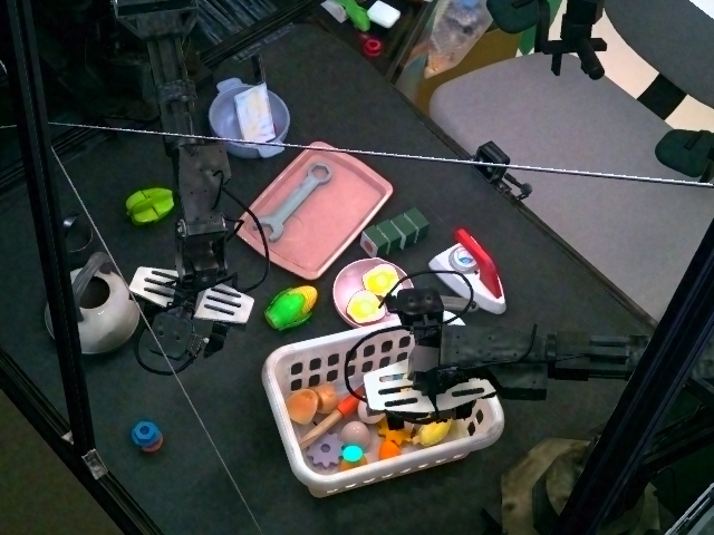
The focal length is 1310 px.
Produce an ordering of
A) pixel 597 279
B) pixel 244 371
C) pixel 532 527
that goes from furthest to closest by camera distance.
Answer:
1. pixel 597 279
2. pixel 244 371
3. pixel 532 527

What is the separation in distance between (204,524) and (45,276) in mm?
484

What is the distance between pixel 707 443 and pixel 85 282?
791 mm

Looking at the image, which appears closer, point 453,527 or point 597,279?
point 453,527

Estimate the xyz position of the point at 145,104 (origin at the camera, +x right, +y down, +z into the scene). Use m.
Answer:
(-0.314, -0.243, 1.943)

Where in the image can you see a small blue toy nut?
[151,427]

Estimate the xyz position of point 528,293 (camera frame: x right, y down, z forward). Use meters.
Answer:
(0.247, 0.038, 1.880)

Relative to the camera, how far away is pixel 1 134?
1937 millimetres

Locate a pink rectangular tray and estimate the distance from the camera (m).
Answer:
[351, 197], 1.935 m

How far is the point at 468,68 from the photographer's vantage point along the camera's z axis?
2.78 metres

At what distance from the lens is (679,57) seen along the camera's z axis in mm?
2397

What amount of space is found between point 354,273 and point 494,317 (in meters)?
0.21

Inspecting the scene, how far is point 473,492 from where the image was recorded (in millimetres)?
1704

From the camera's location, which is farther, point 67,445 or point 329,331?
point 329,331

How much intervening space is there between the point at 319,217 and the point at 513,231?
28.9cm

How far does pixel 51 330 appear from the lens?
174.1 centimetres

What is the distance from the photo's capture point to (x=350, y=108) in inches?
79.99

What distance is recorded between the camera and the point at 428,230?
192.3cm

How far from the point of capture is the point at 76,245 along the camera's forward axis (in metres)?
1.84
